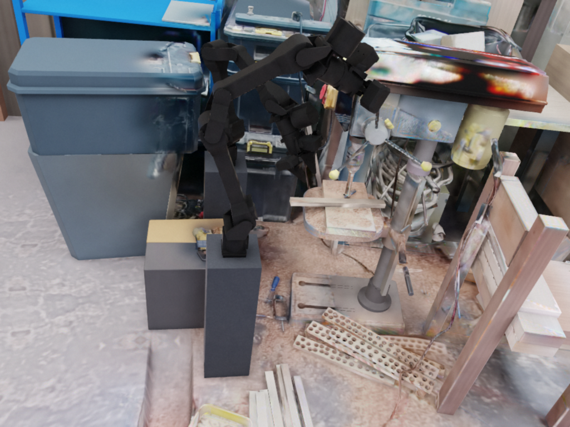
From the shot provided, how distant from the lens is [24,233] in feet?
6.371

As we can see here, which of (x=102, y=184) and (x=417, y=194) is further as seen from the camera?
(x=102, y=184)

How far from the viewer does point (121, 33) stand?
215.1 centimetres

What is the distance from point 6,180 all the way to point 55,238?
0.512 meters

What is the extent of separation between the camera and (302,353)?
161.9 cm

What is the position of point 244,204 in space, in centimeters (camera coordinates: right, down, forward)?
(-9.9, -2.1, 119.0)

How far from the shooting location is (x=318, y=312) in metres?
1.714

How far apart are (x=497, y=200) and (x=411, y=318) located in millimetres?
665

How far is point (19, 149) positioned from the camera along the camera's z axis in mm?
2425

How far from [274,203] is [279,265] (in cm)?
29.3

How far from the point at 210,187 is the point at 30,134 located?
584mm

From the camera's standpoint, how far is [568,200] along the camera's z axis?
5.870 ft

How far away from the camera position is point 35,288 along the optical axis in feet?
5.642

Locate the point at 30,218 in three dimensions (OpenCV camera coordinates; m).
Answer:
(-1.058, 0.020, 2.019)

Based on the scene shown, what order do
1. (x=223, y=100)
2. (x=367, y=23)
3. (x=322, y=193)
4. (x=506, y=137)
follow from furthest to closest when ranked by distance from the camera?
(x=506, y=137) → (x=367, y=23) → (x=322, y=193) → (x=223, y=100)

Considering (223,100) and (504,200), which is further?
(504,200)

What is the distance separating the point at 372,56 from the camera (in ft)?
3.448
